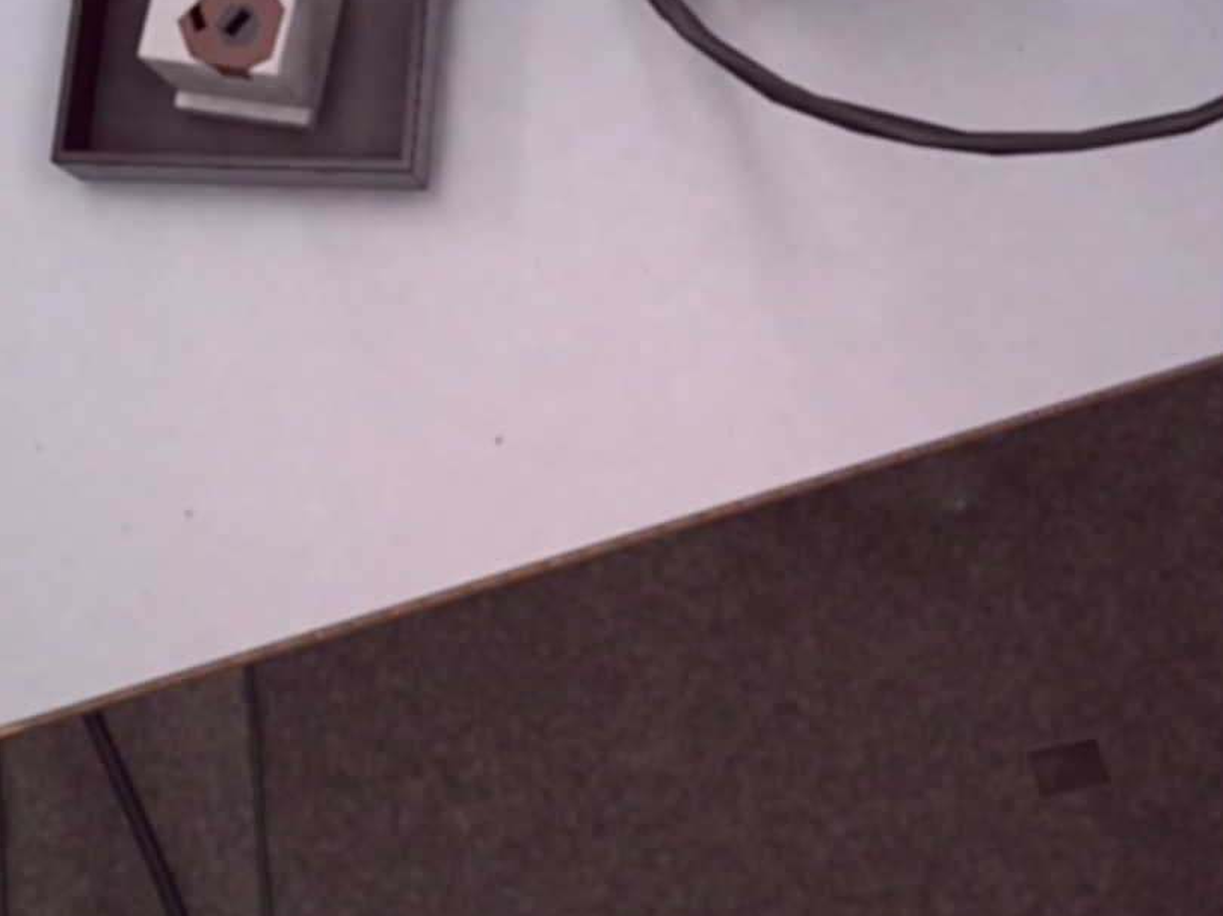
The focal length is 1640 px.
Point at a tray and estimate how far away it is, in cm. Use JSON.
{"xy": [379, 95], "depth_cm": 53.6}
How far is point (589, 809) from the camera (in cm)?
105.9
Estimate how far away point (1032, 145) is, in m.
0.34
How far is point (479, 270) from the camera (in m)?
0.52
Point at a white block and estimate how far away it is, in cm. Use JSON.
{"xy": [277, 2], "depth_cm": 50.0}
